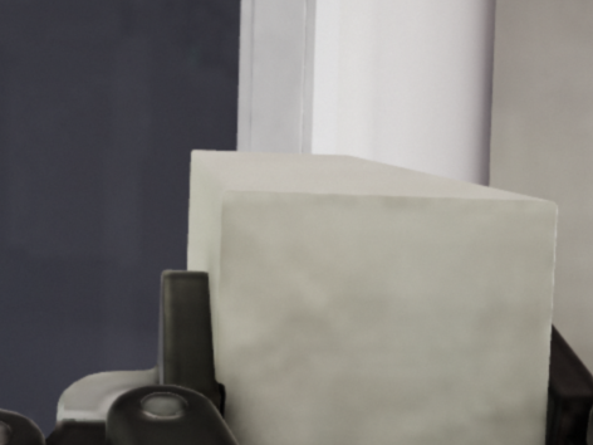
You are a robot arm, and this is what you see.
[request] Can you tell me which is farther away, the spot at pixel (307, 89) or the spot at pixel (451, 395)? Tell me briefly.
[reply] Farther: the spot at pixel (307, 89)
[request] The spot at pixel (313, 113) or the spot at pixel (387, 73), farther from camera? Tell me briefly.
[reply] The spot at pixel (387, 73) is deeper.
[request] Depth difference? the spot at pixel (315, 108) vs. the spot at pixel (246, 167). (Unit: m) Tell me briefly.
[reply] That's about 1.2 m.
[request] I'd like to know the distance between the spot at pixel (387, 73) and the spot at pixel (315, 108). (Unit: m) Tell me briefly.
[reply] About 0.5 m, straight-line.
